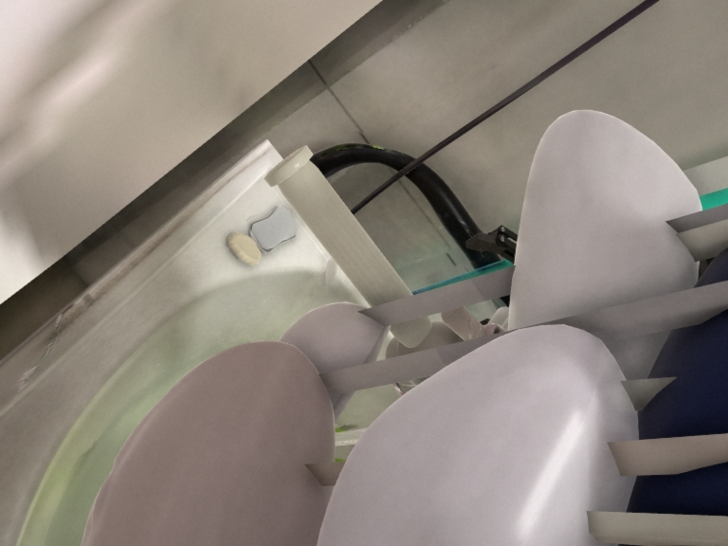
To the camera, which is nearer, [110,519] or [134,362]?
[110,519]

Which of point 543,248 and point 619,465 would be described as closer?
point 619,465

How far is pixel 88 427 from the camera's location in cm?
55.1

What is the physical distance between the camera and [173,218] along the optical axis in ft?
1.887

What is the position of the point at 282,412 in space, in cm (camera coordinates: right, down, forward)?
(-3.5, 6.1, 26.8)

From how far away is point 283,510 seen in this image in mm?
245

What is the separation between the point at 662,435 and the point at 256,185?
1.843 ft

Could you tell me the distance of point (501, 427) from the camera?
164 mm

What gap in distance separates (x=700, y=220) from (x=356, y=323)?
0.169 m

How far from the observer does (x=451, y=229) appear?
2.602 feet

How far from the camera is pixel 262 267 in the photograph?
0.654 metres

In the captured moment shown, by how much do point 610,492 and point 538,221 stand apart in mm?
114

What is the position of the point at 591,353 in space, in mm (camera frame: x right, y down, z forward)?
(71, 25, 194)

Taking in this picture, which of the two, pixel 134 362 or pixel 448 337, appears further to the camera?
pixel 134 362

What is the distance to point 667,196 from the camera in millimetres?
236

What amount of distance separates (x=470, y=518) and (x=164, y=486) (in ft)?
0.424

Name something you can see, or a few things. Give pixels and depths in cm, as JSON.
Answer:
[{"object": "flat grey slab", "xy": [264, 230], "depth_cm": 66.4}]

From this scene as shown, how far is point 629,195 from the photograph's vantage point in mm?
231
